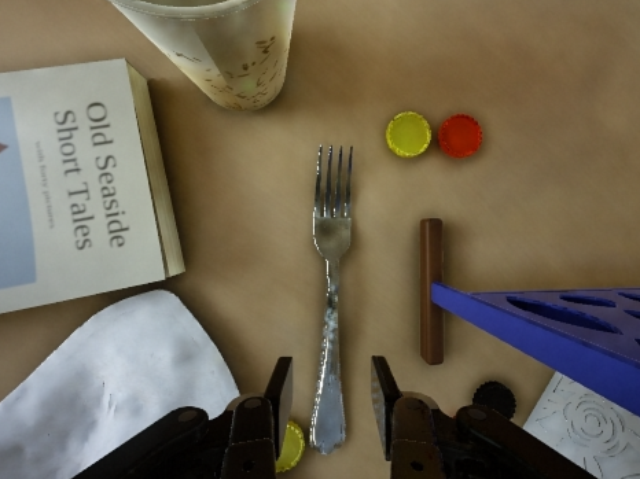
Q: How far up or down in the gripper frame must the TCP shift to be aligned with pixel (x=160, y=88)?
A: Up by 6.5 in
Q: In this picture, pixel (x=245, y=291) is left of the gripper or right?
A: Left
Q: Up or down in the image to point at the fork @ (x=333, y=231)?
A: Up
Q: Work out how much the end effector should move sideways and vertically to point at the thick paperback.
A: Left by 6.3 in, then up by 3.9 in
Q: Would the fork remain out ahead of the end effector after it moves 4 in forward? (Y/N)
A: N
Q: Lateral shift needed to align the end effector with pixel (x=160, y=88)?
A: Left by 4.5 in
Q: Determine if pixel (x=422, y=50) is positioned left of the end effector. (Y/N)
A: N
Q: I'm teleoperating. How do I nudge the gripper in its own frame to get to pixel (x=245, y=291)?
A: Left by 2.3 in, then up by 1.1 in, then forward by 2.2 in
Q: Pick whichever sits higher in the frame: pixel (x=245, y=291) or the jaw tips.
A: Pixel (x=245, y=291)
